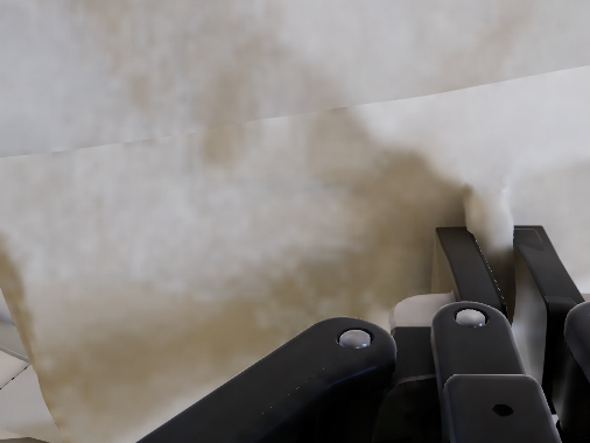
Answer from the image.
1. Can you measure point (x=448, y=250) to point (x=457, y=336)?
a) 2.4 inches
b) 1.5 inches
b
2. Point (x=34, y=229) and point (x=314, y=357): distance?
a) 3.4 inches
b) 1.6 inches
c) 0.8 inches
a
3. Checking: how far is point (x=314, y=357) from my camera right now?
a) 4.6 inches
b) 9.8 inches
a
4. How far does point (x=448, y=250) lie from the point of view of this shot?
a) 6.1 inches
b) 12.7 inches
a
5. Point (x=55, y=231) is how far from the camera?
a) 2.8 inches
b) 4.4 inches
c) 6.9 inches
c
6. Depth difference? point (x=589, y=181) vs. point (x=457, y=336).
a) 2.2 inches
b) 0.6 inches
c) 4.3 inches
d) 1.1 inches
a
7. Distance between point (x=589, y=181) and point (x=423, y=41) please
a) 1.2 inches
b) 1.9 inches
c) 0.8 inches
b
